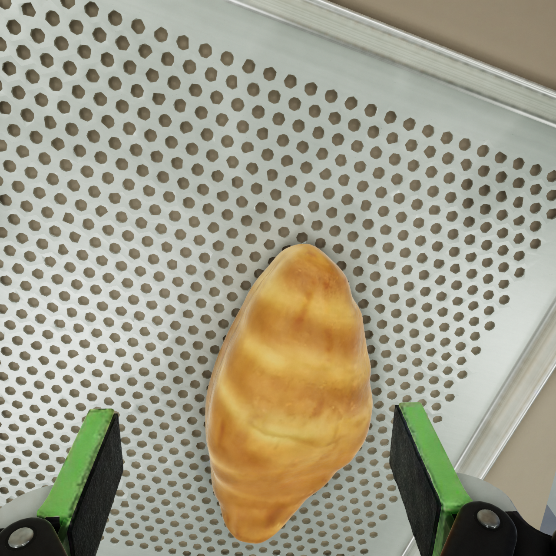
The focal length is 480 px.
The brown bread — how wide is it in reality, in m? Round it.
0.07 metres
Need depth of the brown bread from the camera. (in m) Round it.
0.18 metres
